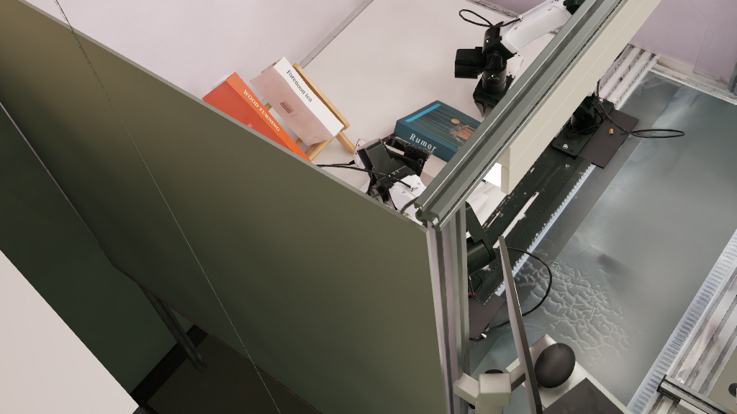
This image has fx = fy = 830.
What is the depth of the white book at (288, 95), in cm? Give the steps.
Physical size ≈ 22.3 cm
Opposite edges: (266, 68), (326, 139)
Size in the image = √((326 - 266)² + (139 - 68)²) = 93 px
Distance from the camera = focal length · physical size / size in the image = 830 · 22.3 / 93 = 199.0 cm
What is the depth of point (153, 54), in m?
1.888
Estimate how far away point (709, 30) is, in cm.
204.3
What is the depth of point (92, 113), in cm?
128.8
